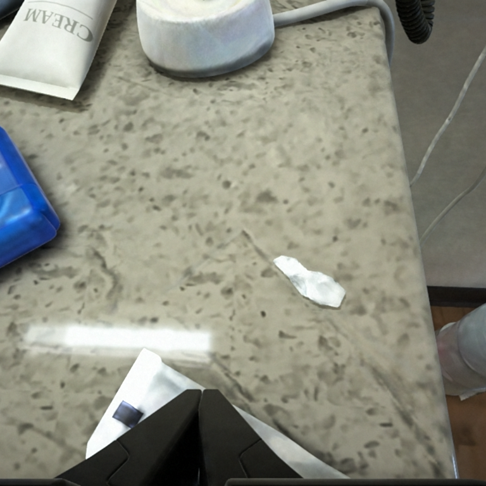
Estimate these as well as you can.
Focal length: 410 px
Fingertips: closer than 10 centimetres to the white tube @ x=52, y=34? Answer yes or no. no
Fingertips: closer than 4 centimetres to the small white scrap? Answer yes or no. no
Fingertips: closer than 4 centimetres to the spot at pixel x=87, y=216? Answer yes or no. no
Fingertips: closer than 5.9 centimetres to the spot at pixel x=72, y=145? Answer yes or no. no
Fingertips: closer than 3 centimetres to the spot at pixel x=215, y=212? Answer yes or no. no
